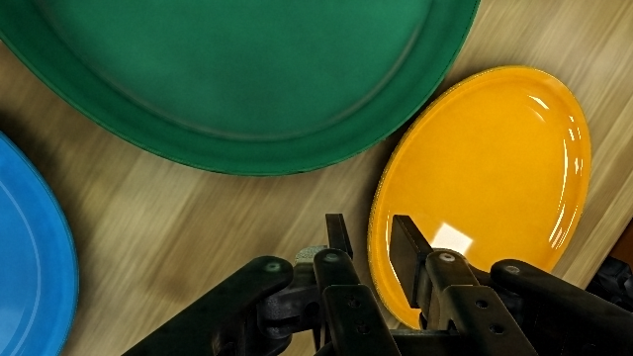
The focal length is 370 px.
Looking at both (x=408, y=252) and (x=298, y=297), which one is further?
(x=408, y=252)

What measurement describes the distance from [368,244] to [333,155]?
0.071 m

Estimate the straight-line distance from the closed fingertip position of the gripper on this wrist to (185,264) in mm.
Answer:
88

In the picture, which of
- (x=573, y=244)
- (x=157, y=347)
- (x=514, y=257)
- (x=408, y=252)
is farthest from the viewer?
(x=573, y=244)

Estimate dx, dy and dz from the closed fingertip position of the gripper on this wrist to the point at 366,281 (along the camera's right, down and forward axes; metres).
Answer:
(0.009, 0.038, 0.061)

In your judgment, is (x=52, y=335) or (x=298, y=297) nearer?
(x=298, y=297)

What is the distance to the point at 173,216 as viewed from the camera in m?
0.170

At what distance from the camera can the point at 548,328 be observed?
0.358 feet

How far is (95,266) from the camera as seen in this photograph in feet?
0.534

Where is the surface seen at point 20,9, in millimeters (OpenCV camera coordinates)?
(-88, -50, 110)

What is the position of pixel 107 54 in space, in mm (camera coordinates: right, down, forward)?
(-72, -42, 127)

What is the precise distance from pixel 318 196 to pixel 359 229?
0.035m

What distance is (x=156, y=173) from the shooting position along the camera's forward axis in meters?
0.162

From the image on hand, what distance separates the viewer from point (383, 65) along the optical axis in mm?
171

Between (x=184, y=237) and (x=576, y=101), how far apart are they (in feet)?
0.805

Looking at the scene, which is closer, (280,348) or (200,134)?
(280,348)

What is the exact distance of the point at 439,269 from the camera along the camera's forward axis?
0.111 metres

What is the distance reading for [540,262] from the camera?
275 millimetres

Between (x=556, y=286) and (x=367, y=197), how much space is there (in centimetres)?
11.3

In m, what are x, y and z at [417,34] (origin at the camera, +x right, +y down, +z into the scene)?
(0.048, -0.068, 0.174)

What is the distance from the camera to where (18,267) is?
149 mm

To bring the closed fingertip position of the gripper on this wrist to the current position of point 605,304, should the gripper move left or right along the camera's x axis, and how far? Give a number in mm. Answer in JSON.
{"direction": "right", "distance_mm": 53}

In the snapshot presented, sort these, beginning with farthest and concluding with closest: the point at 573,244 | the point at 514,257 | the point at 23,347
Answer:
the point at 573,244
the point at 514,257
the point at 23,347

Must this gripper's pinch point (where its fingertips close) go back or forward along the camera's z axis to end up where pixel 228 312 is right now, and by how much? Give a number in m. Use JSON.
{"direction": "back", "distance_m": 0.075}

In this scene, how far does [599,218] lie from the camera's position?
300 millimetres

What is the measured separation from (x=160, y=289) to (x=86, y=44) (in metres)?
0.112

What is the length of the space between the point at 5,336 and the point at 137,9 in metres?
0.144
